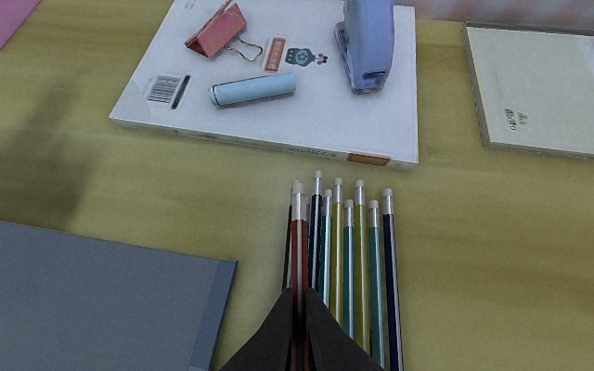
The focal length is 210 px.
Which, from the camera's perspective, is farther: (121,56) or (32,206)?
(121,56)

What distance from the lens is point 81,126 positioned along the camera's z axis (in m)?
0.172

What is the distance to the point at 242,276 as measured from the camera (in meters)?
0.134

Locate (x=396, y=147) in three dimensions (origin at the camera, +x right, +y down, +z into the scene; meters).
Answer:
(0.073, -0.027, 0.153)

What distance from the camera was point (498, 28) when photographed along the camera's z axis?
208 millimetres

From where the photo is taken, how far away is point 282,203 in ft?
0.498

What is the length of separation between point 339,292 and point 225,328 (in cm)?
7.0

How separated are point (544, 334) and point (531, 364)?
1.9 cm

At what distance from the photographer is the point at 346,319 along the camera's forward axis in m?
0.121

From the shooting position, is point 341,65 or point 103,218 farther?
point 341,65

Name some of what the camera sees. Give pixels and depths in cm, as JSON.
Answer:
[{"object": "light blue stapler", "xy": [376, 31], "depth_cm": 13.6}, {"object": "pink binder clip", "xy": [202, 45], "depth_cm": 17.3}, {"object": "dark blue striped pencil", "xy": [386, 202], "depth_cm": 14.6}, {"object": "yellow striped pencil", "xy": [358, 244], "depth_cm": 13.6}, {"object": "teal striped pencil", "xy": [326, 244], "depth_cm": 13.4}]

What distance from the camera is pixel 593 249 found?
0.456ft

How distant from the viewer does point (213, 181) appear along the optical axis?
15.7 centimetres

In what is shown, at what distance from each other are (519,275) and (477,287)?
0.096 ft

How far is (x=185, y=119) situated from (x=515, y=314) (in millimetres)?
257

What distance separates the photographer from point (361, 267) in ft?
0.425

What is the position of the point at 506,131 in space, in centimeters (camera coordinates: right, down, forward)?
(16.4, -4.3, 16.4)
